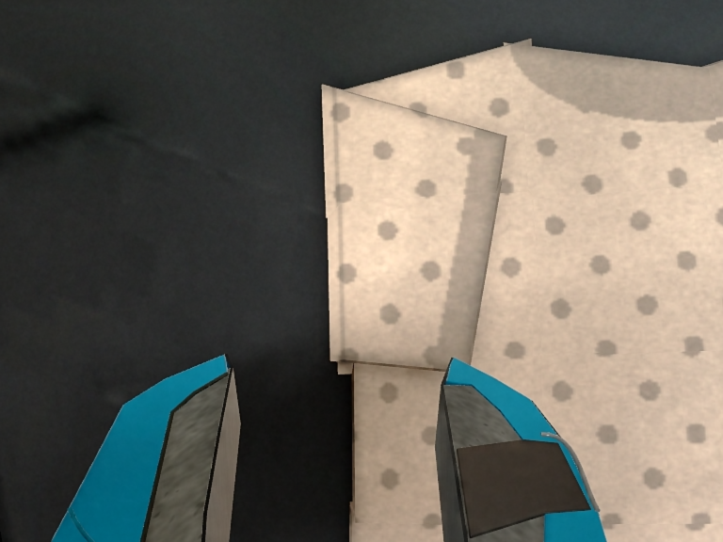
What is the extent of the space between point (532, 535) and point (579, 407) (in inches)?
6.90

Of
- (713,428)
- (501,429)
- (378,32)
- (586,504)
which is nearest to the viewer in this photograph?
(586,504)

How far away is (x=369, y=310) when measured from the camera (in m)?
0.278

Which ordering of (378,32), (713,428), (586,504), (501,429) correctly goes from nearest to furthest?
(586,504) → (501,429) → (713,428) → (378,32)

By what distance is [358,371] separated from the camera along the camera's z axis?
0.918ft

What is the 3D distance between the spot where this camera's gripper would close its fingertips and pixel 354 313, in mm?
104

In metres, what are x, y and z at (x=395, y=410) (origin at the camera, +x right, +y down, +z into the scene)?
(0.015, 0.060, 0.278)

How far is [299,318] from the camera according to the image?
0.944ft

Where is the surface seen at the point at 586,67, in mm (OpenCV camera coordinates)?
(99, -89, 285)

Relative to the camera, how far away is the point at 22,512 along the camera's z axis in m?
0.288

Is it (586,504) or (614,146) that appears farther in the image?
(614,146)

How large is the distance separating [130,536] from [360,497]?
0.178 metres

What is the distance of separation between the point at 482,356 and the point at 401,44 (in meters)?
0.144

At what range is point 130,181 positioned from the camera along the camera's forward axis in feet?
0.975

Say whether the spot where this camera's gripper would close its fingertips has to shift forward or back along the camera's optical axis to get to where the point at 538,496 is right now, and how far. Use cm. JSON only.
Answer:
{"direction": "back", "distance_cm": 5.6}

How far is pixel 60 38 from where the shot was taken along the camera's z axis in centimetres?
30.5

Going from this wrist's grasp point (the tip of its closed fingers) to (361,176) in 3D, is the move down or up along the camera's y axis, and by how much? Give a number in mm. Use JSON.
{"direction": "up", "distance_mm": 71}

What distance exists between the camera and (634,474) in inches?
10.63

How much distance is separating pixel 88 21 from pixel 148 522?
0.267m

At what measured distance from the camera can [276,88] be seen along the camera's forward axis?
29.7 centimetres

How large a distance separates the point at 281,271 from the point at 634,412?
16.2 centimetres

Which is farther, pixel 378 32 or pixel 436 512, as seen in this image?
pixel 378 32

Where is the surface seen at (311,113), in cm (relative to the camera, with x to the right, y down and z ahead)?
(-2.3, -7.2, 29.5)

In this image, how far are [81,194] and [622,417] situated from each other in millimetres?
258

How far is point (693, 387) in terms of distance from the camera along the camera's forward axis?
271mm

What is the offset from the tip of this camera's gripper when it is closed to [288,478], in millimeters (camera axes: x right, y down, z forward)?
(-26, 61, 108)
